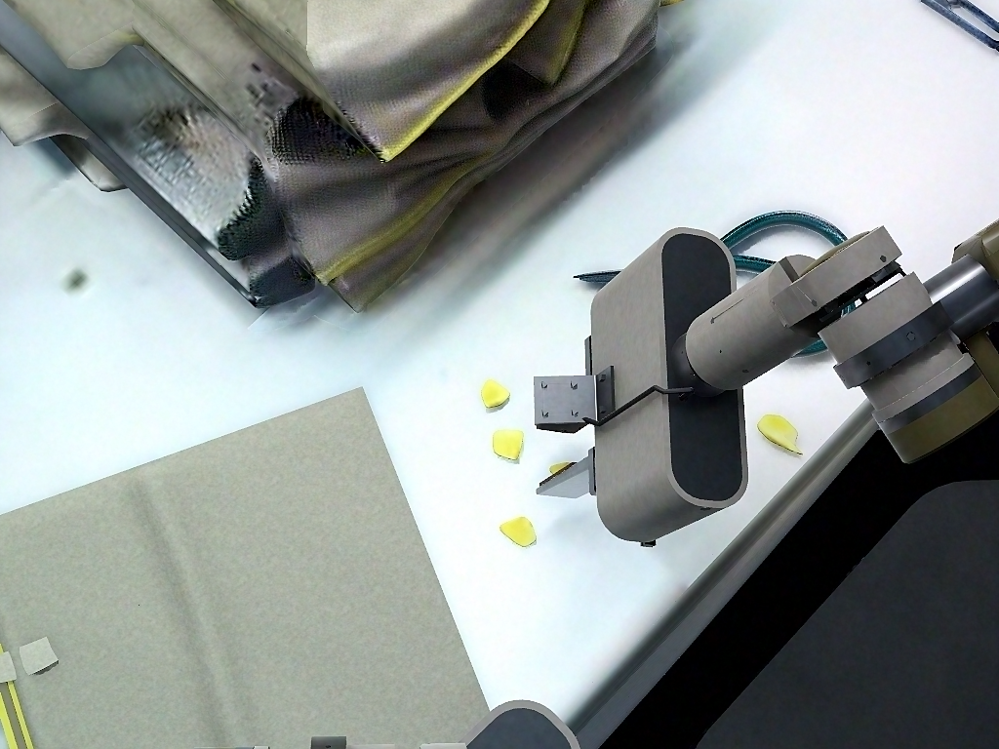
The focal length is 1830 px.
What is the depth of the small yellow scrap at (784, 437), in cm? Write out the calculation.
True size ≈ 3.3 cm
Endpoints: (763, 416), (801, 454)
Size in the image = √((801 − 763)² + (454 − 416)²) = 54 px
Distance = focal length × true size / size in the image = 1830 × 3.3 / 54 = 111.8 cm
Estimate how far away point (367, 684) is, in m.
1.06
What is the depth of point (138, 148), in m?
1.11
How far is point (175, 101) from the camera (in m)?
1.10
